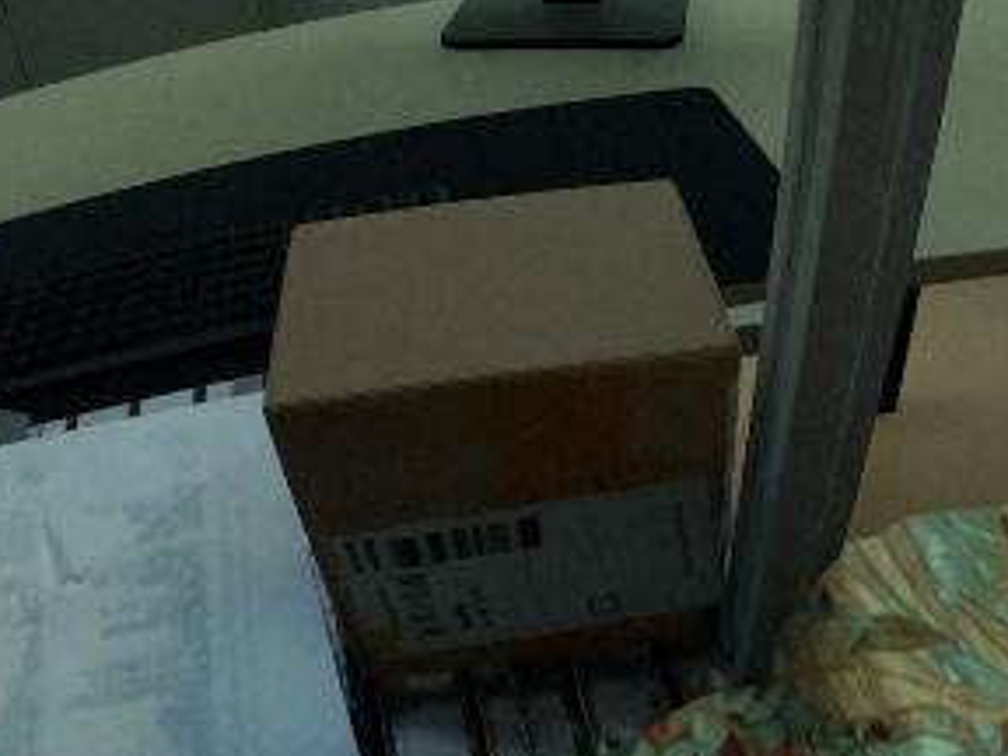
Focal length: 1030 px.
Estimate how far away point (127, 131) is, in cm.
85.1
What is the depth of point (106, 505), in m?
0.405
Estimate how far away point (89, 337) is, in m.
0.601
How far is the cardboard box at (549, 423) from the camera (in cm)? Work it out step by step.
True size ≈ 14.7 cm
Opposite edges: (276, 458), (737, 400)
Size in the image = √((737 − 276)² + (458 − 400)²) = 465 px
Depth = focal length × true size ÷ size in the image = 1030 × 14.7 ÷ 465 = 32.6 cm
